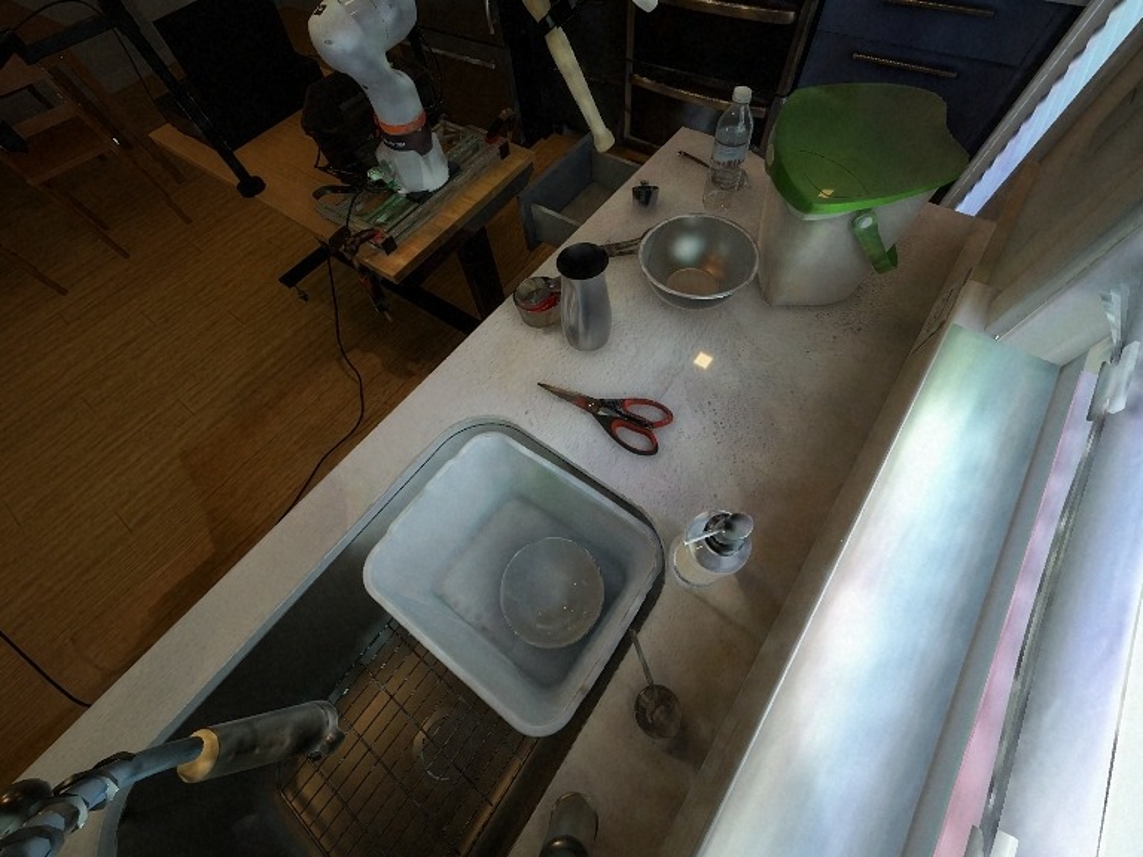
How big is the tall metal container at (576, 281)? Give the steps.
True size ≈ 16.6 cm
Opposite edges: (581, 242), (587, 351)
Size in pixels = √((587 − 581)² + (351 − 242)²) = 109 px
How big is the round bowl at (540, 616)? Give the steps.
True size ≈ 17.1 cm
Opposite edges: (500, 592), (603, 592)
Size in pixels = 603 − 500 = 103 px
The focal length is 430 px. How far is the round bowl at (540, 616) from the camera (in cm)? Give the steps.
Distance from the camera = focal length × true size ÷ size in pixels = 430 × 17.1 ÷ 103 = 71.4 cm
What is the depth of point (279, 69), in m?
1.390
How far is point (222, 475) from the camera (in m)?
1.715
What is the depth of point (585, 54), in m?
2.087
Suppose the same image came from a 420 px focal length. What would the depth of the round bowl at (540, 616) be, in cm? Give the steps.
Distance from the camera = focal length × true size ÷ size in pixels = 420 × 17.1 ÷ 103 = 69.7 cm
